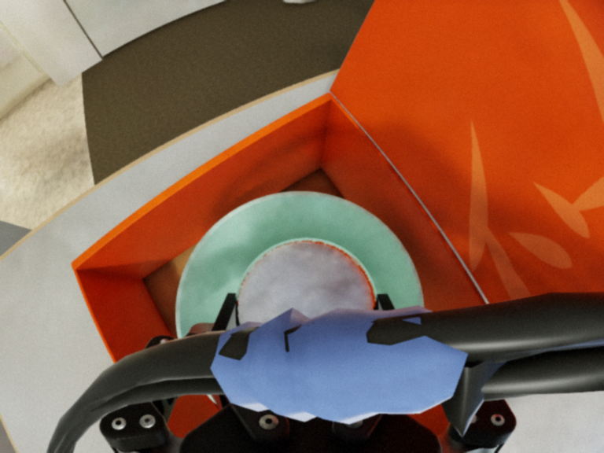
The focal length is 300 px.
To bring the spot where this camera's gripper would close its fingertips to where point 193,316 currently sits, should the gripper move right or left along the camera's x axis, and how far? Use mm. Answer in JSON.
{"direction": "left", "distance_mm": 73}

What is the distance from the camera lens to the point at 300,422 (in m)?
0.083

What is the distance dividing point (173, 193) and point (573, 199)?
19.6 cm

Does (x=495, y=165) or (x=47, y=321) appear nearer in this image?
(x=495, y=165)

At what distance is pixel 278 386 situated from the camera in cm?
2.3

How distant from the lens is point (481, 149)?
115 mm

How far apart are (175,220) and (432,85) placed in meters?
0.171

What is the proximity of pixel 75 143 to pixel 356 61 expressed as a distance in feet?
4.911

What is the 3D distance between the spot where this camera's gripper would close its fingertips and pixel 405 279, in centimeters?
6.6

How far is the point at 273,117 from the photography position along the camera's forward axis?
28.6cm

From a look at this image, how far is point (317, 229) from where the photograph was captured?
22.2 cm

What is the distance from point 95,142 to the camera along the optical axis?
1112 millimetres

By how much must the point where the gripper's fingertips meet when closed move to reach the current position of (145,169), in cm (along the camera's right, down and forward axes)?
(-15.8, -10.4, 9.1)

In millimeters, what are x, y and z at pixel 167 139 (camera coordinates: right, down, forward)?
(-547, -354, 1114)

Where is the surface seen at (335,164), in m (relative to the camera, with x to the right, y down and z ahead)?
(0.027, -0.049, 0.236)

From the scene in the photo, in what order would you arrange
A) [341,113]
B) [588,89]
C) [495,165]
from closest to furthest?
[588,89]
[495,165]
[341,113]

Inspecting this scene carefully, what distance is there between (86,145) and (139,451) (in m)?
1.475

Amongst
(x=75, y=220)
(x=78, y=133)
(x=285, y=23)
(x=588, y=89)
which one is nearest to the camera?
(x=588, y=89)

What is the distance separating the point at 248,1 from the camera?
4.420ft

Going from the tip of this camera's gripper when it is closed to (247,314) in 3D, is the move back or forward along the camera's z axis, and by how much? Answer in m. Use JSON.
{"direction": "back", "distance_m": 0.045}

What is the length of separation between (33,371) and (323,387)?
1.261ft

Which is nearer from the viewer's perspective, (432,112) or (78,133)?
(432,112)

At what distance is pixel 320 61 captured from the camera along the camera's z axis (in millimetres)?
1228

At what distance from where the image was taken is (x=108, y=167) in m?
1.081

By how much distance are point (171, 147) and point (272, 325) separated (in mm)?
294

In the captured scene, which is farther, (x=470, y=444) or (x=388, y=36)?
(x=388, y=36)

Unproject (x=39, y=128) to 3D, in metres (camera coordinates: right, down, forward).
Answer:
(-1.425, -0.532, 1.141)
